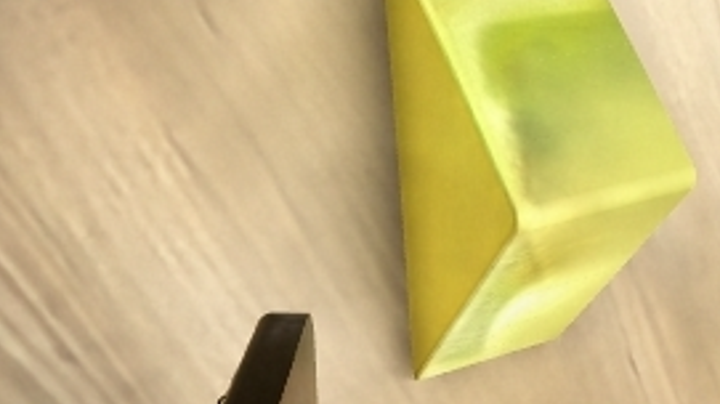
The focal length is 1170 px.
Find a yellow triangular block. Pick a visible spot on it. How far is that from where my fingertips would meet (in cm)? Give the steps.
Where the fingertips would meet: at (546, 358), depth ≈ 16.3 cm
Yellow triangular block: at (577, 126), depth ≈ 21.7 cm
Ahead = object depth - fingertip depth = 21.7 - 16.3 = 5.4 cm
Right of the fingertips ≈ 0.9 cm
Down from the fingertips ≈ -3.8 cm
Straight-line distance = √(ahead² + right² + down²) = √(5.4² + 0.9² + (-3.8)²) = 6.7 cm
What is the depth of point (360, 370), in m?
0.259
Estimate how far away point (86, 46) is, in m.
0.211
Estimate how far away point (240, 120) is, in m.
0.229
